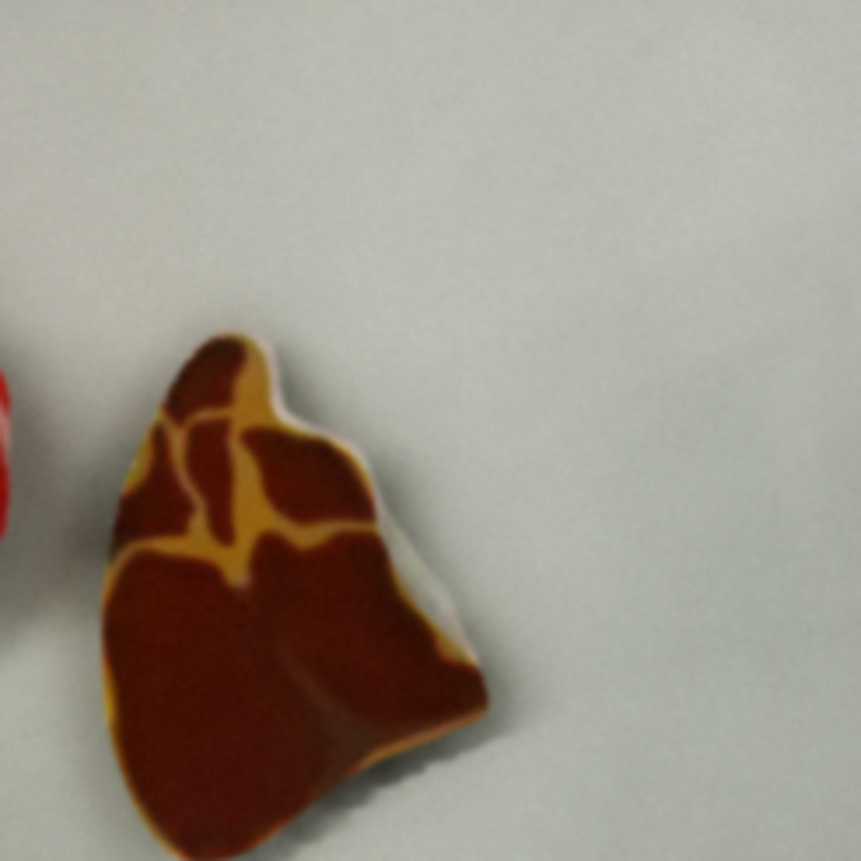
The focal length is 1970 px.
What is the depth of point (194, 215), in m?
0.344
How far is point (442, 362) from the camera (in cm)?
35.6
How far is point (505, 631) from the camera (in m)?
0.368
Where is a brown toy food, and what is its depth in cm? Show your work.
Pixel: (278, 537)
Endpoints: (143, 440), (339, 783)
Size in pixels = √((339 - 143)² + (783 - 440)²) = 395 px
Real size ≈ 7.0 cm
Distance from the camera = focal length · real size / size in pixels = 1970 · 7.0 / 395 = 34.9 cm
